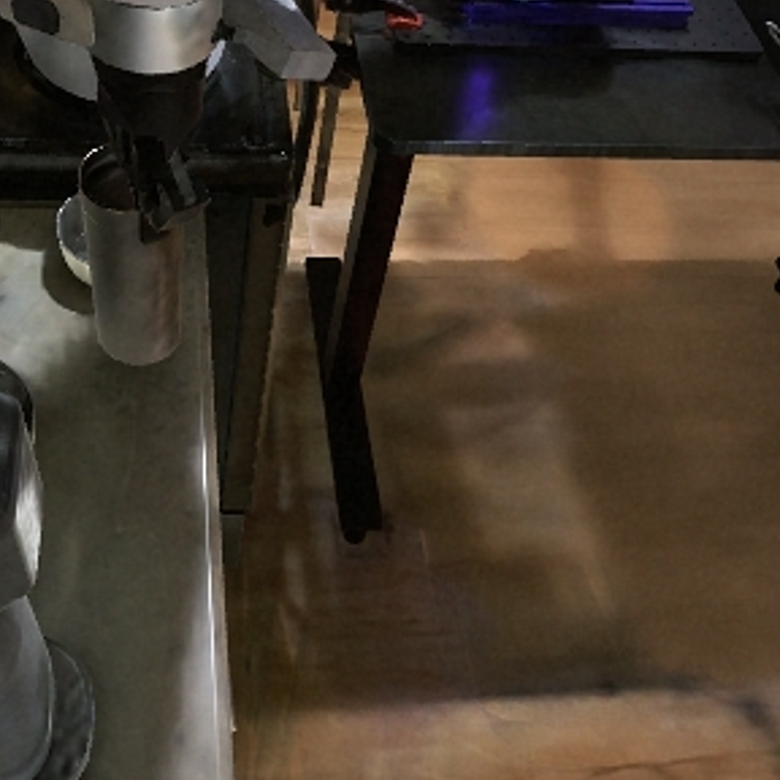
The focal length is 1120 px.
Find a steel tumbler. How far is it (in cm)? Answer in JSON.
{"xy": [134, 277], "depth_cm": 85.9}
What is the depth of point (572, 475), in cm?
202.7
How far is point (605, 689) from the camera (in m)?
1.775
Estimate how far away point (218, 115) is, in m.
1.153
